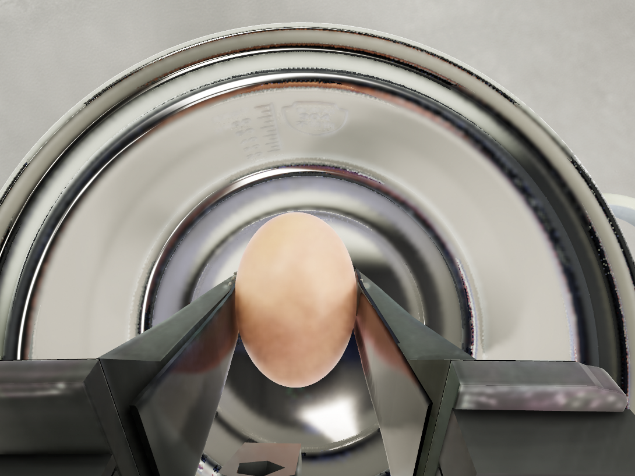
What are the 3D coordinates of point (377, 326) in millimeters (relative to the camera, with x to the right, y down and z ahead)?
(17, 25, 103)

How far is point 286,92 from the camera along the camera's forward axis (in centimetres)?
15.3

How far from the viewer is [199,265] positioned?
0.709ft

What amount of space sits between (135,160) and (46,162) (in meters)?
0.030

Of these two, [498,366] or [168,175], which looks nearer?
[498,366]

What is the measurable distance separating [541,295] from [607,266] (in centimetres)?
2.6

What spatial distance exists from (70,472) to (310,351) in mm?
64

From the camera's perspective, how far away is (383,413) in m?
0.101

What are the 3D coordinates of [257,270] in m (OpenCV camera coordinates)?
(-0.018, 0.010, 0.114)

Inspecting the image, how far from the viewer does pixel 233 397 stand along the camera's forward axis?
0.664 ft

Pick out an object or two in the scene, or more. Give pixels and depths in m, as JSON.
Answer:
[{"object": "brown egg", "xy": [290, 261], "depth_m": 0.112}]

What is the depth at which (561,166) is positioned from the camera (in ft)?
0.450

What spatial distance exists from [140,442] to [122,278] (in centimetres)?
13.2

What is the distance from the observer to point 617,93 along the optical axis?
285mm

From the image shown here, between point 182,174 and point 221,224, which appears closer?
point 182,174

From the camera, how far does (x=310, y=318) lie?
0.109 metres

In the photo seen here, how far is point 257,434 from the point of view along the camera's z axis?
201 mm

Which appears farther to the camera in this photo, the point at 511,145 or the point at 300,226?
the point at 511,145
